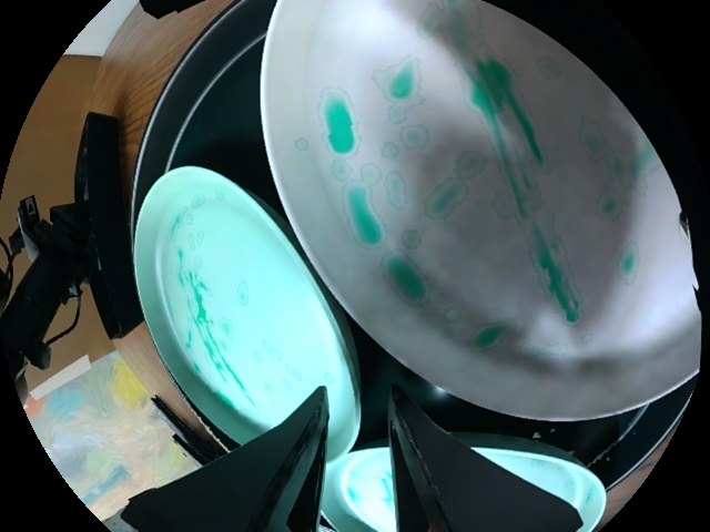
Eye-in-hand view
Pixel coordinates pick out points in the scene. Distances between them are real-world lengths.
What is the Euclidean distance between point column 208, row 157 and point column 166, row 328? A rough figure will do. 6 inches.
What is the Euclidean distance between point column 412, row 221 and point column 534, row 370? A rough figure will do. 3 inches.
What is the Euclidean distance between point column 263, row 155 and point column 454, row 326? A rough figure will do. 4 inches.
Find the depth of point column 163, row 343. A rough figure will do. 6 inches.
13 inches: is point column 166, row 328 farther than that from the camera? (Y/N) N.
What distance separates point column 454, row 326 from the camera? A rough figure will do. 3 inches.
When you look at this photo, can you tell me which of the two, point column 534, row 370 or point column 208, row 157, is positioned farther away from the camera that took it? Point column 208, row 157.
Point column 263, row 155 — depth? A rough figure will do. 4 inches.
